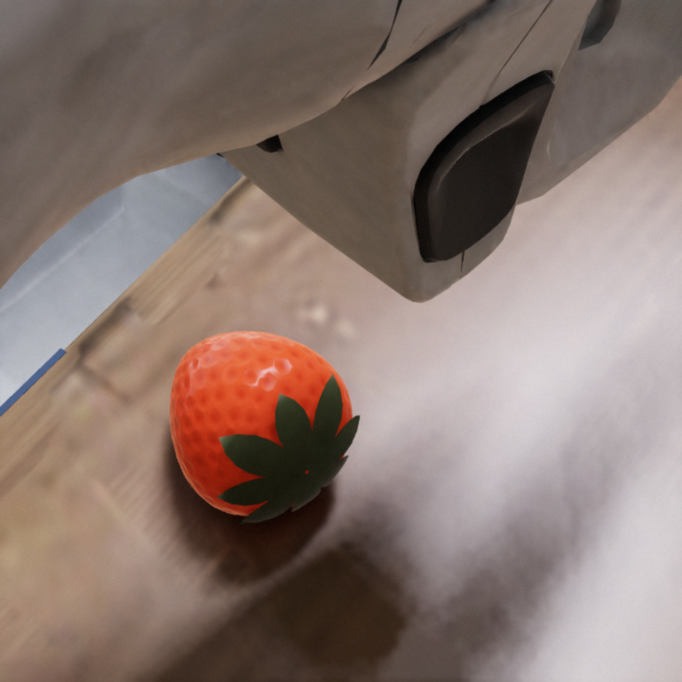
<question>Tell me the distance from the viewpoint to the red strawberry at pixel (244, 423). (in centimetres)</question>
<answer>27.3</answer>
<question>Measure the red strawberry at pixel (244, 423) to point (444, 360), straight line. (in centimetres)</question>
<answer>7.6</answer>
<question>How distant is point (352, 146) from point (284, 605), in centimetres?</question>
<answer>16.1</answer>
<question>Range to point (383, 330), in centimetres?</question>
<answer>33.5</answer>
